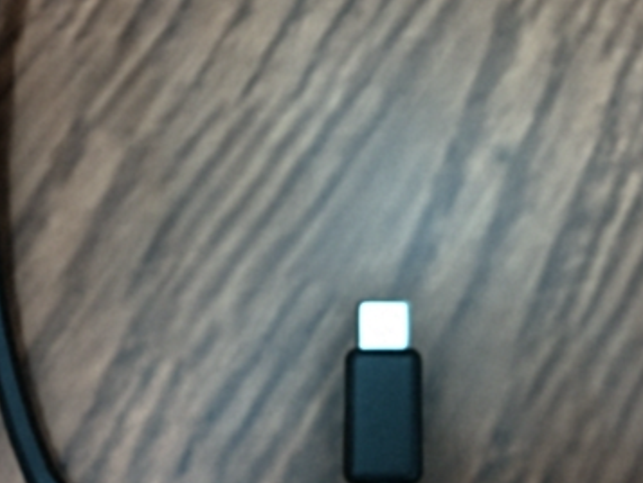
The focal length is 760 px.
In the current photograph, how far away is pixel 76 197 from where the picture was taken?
0.122 meters

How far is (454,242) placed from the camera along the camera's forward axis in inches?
4.56

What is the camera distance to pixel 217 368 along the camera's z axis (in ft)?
0.370

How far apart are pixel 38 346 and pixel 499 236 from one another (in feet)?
0.233

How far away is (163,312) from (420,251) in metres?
0.040

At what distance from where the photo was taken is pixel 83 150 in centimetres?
12.4

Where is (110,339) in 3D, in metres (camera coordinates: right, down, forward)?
(-0.031, 0.015, 0.115)

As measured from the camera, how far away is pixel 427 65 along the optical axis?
0.125 meters

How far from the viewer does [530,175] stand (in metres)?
0.118

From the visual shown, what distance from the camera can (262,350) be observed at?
0.113 metres

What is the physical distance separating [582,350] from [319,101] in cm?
5.7

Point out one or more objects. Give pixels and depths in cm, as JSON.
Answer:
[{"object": "small usb plug", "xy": [382, 400], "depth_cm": 10.4}]

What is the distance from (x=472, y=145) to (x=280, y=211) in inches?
1.28

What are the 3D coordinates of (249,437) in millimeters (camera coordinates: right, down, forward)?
(-10, 28, 110)

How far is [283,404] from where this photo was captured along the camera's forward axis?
0.111 metres
